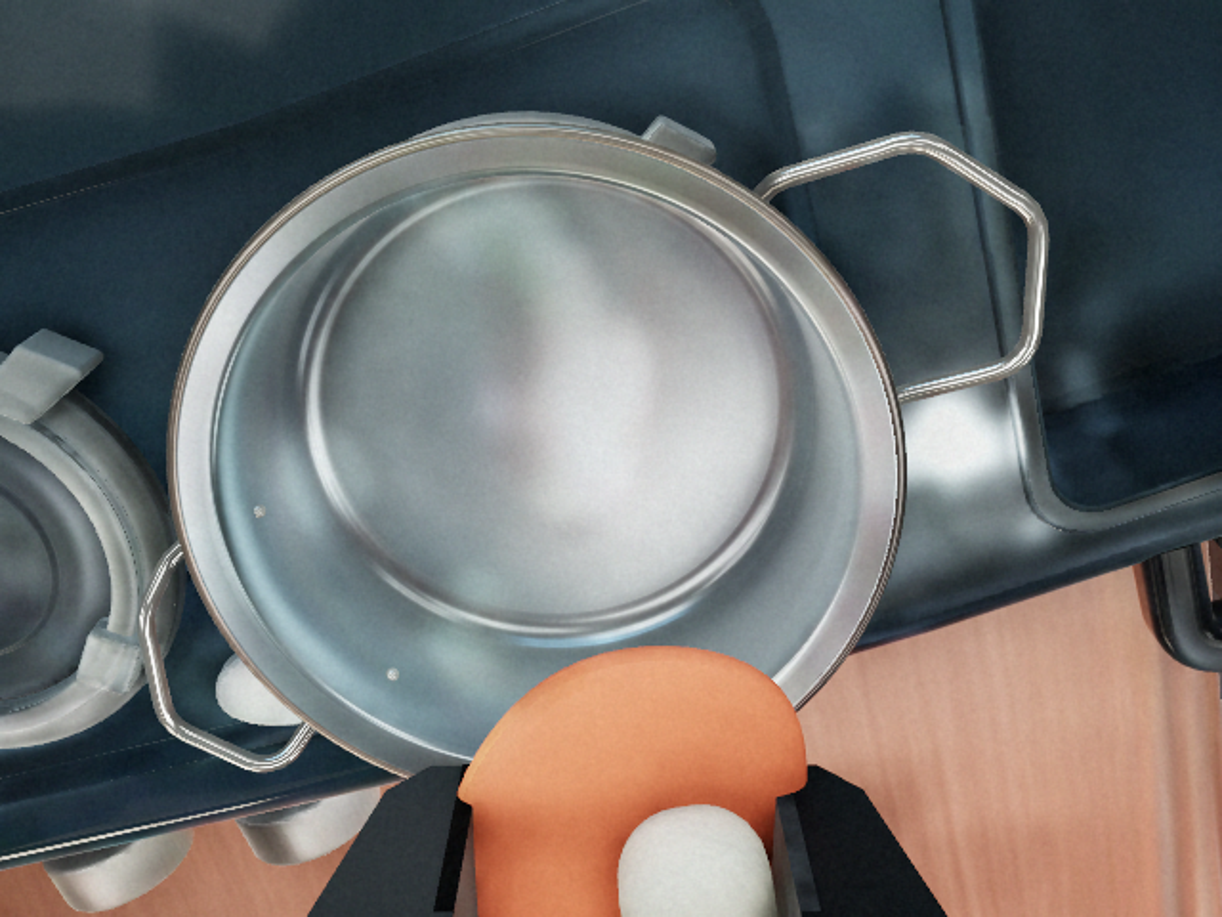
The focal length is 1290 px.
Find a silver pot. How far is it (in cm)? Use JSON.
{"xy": [480, 316], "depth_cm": 19.9}
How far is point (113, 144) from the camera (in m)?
0.20
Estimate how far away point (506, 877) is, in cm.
14.2
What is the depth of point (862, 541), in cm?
17.6
